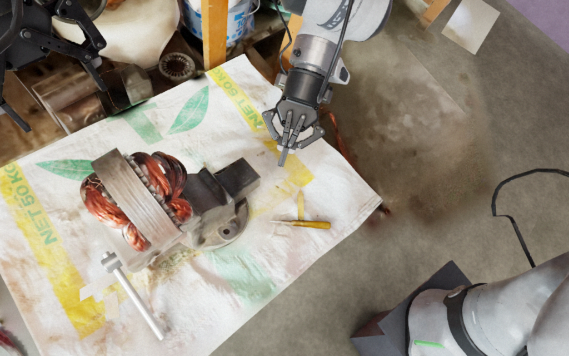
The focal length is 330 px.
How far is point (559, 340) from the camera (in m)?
0.299
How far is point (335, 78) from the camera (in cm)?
61.3
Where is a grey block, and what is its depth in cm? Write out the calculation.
Location: (138, 88)
Edge pixels: (125, 87), (149, 78)
Apparent size = sqrt((149 - 125)^2 + (87 - 78)^2) = 26 px
Physical size: about 6.3 cm
Depth = focal length * physical size / apparent size = 330 * 6.3 / 26 = 80.0 cm
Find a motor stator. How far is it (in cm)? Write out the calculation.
Location: (135, 203)
Edge pixels: (99, 157), (179, 224)
Apparent size = sqrt((179 - 99)^2 + (224 - 157)^2) = 104 px
Physical size: about 13.4 cm
Depth = focal length * physical size / apparent size = 330 * 13.4 / 104 = 42.5 cm
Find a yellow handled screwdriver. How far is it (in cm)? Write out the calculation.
Location: (304, 224)
Edge pixels: (268, 221), (330, 225)
Apparent size = sqrt((330 - 268)^2 + (225 - 221)^2) = 62 px
Physical size: about 13.2 cm
Depth = focal length * physical size / apparent size = 330 * 13.2 / 62 = 70.3 cm
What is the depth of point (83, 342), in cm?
54.3
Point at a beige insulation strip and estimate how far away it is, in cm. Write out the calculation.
Location: (113, 311)
Edge pixels: (110, 293), (112, 318)
Apparent size = sqrt((112 - 110)^2 + (318 - 293)^2) = 25 px
Physical size: about 4.2 cm
Depth = focal length * physical size / apparent size = 330 * 4.2 / 25 = 55.4 cm
